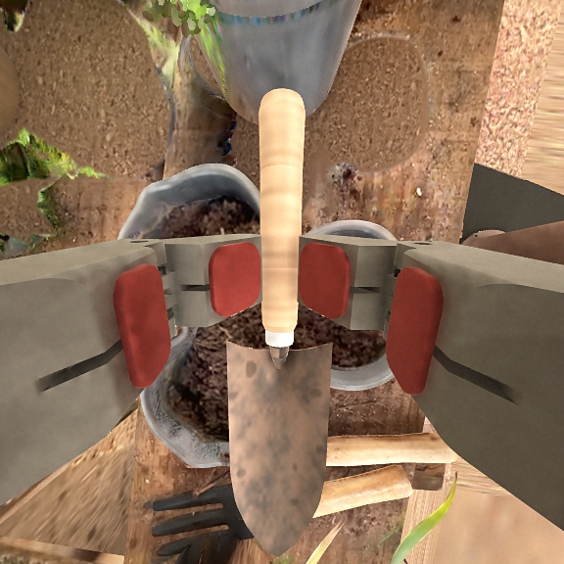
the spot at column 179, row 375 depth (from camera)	187 mm.
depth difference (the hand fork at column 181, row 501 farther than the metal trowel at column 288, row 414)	79 mm.
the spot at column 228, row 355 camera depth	139 mm.
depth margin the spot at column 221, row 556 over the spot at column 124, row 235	38 mm.
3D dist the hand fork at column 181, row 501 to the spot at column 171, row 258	263 mm.
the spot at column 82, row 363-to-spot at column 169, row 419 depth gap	131 mm.
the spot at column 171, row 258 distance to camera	97 mm.
